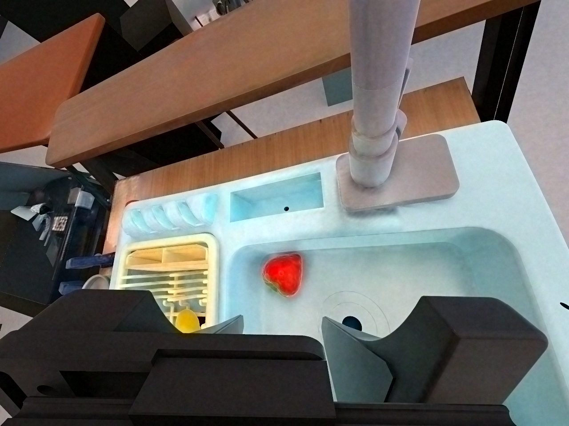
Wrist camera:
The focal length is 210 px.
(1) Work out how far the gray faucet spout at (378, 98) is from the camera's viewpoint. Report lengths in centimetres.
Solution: About 8.0 centimetres.
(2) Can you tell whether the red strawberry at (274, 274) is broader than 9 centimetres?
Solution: No.
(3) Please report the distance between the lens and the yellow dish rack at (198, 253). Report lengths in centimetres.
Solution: About 22.2 centimetres.
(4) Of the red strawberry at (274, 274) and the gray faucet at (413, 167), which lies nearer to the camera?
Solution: The gray faucet.
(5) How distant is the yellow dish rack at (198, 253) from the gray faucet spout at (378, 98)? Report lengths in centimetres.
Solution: About 21.0 centimetres.
